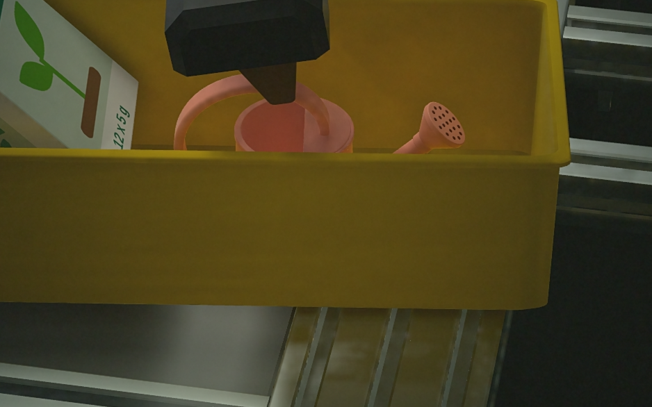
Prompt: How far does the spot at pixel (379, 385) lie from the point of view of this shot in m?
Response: 1.22 meters

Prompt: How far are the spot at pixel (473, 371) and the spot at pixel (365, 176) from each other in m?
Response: 0.10 meters

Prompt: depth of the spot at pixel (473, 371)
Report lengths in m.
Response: 1.21 meters

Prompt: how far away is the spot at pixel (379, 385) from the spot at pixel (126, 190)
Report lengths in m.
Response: 0.14 meters

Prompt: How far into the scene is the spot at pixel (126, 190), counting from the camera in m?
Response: 1.20 meters

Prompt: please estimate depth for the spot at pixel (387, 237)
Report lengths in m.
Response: 1.21 meters

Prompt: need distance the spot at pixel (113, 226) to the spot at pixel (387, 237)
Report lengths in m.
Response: 0.11 meters

